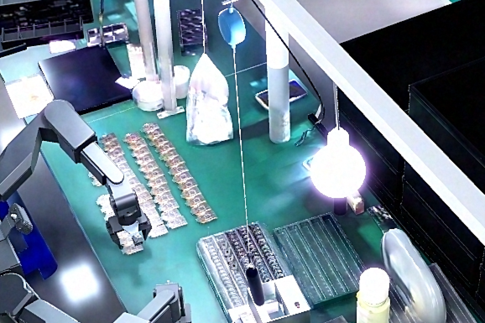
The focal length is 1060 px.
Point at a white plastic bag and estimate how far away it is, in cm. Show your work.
Location: (209, 79)
Edge pixels: (187, 98), (228, 98)
Size in pixels = 228 − 187 = 41 px
True size ≈ 12.7 cm
Depth = focal length × true size / size in pixels = 1060 × 12.7 / 41 = 328.3 cm
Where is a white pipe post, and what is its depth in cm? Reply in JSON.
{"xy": [282, 123], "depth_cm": 333.0}
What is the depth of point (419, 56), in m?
3.226
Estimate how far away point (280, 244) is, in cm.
305.9
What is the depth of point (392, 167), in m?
3.075
